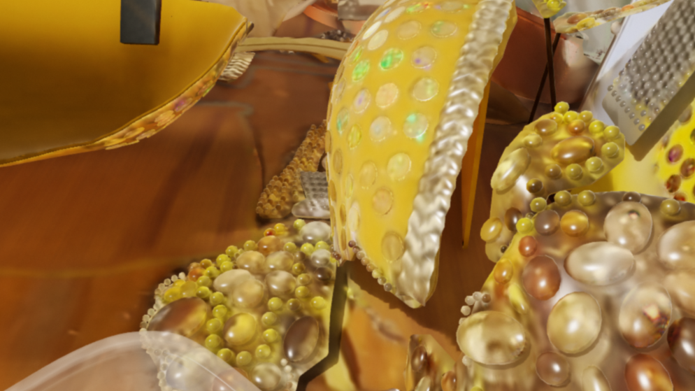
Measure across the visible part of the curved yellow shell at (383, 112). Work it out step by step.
Real size ≈ 7.5 cm
Endpoints: (328, 100), (483, 134)
Size in pixels = sqrt((483 - 328)^2 + (134 - 100)^2) = 159 px
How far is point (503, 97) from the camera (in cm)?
43.5
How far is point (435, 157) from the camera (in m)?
0.189
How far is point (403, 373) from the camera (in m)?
0.241
